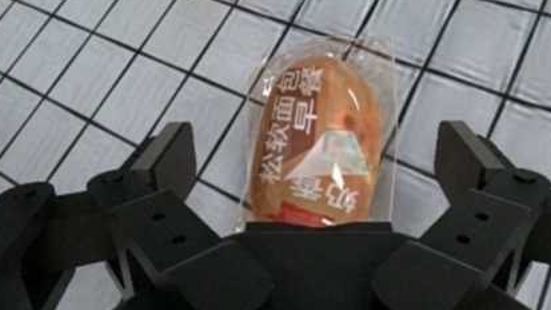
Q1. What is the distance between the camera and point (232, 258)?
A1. 6.8 cm.

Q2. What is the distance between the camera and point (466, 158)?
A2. Around 11.8 cm.

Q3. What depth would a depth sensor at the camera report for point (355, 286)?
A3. Roughly 7.3 cm.

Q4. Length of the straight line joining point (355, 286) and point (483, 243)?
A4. It comes to 2.3 cm.

